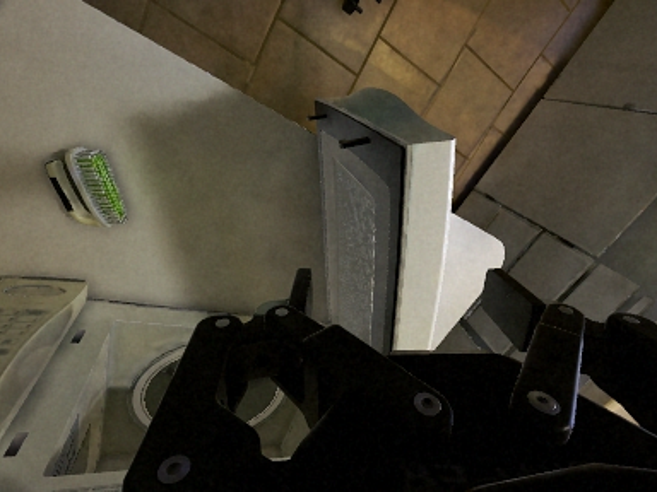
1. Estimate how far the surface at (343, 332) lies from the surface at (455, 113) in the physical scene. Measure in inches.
56.5 inches
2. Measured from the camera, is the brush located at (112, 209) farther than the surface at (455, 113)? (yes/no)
no
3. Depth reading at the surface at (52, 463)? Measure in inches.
13.9 inches
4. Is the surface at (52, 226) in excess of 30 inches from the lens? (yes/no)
no
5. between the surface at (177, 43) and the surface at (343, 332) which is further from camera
the surface at (177, 43)
